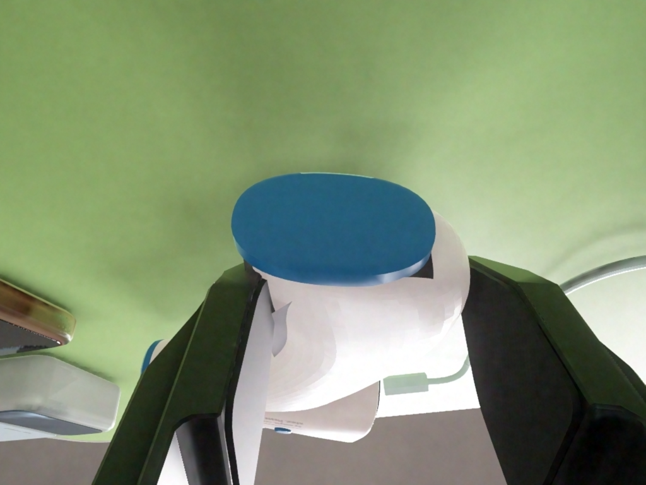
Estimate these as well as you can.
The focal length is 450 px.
1. closer one? the white cord seen at x=388, y=383 / point x=279, y=310
point x=279, y=310
2. closer one? point x=83, y=383 / point x=360, y=199
point x=360, y=199
3. closer one? point x=374, y=298 / point x=2, y=416
point x=374, y=298
4. What's the camera's distance to point x=562, y=312?
6.8 centimeters
5. How far apart are point x=562, y=312 and point x=360, y=199 in real space, point to point?
3.7 centimeters
6. How far are point x=2, y=416 and the white cord seen at x=388, y=383 from each other?
19.2 centimeters
7. Tell me the distance between the camera and point x=373, y=277.
7.6 centimeters
8. Point x=374, y=298 and point x=279, y=310: distance?
2.1 centimeters
